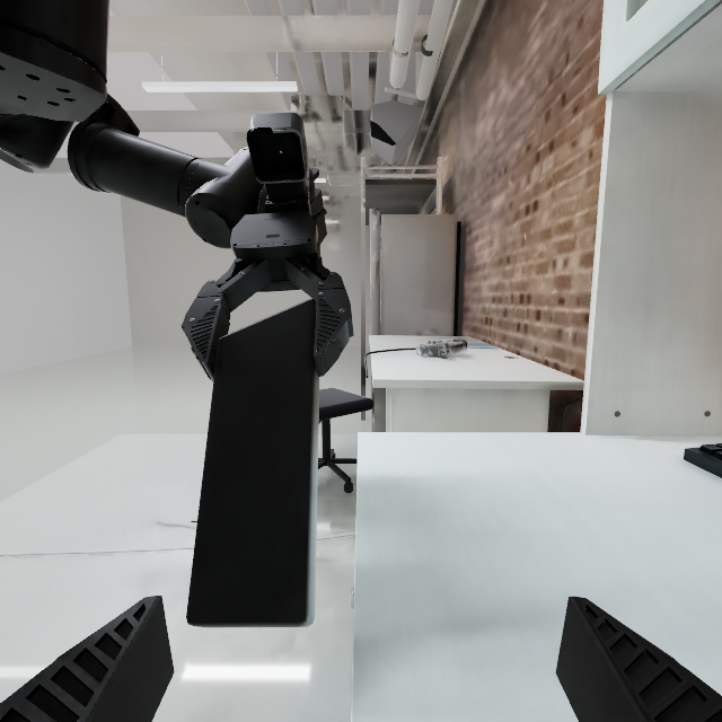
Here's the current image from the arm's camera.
Q1. What depth does the camera see the black case at (270, 376) at? Roughly is fine.
A1. Approximately 32 cm.

Q2. Would you say point (62, 21) or point (149, 707) is farther from the camera?
A2. Point (62, 21).

Q3. What's the distance to the office chair at (333, 407) from the camera position? Roughly is fine.
A3. Approximately 208 cm.

Q4. the depth at point (645, 684)? Roughly is fine.
A4. Looks like 9 cm.

Q5. How far is point (275, 424) from me, looking through this camera? Roughly is fine.
A5. Maybe 30 cm.

Q6. Figure out whether point (212, 283) or point (706, 463) is nearer the camera.
A6. Looks like point (212, 283).

Q7. How far is the office chair at (333, 407) located from the black case at (270, 376)? Roughly is fine.
A7. Around 178 cm.

